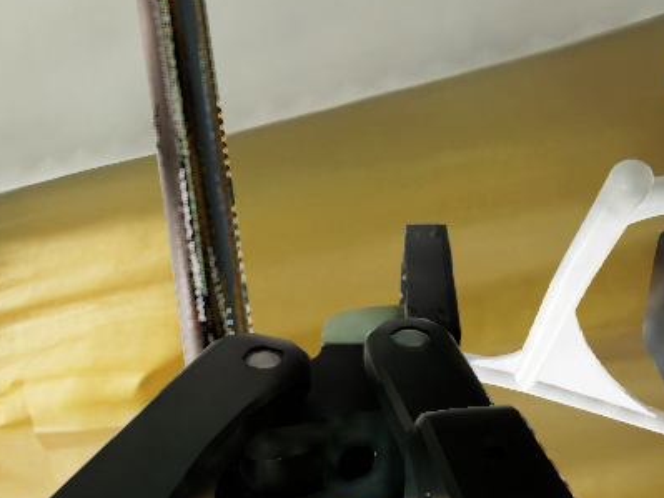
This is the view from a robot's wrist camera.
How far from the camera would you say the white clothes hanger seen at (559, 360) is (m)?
0.225 metres.

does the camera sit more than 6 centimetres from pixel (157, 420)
Yes.

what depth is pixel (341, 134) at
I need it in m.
1.535 metres.

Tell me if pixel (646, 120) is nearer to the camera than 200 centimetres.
Yes.

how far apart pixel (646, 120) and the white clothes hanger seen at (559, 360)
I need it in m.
1.218 metres.

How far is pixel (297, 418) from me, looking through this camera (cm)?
11.7 centimetres.

